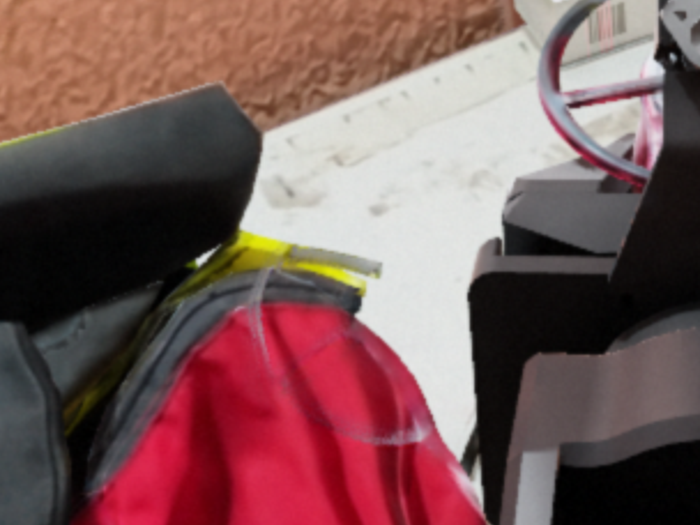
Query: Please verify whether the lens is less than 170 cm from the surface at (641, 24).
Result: yes
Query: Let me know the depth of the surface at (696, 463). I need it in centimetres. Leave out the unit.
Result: 34.2
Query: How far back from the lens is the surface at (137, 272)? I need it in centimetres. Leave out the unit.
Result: 52.8
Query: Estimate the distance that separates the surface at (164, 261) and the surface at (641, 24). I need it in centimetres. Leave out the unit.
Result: 28.1
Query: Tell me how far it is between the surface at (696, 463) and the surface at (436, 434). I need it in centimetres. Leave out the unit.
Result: 19.5
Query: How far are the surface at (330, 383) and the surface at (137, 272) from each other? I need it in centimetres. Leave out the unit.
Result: 5.8
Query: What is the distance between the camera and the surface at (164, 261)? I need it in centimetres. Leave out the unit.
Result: 53.0
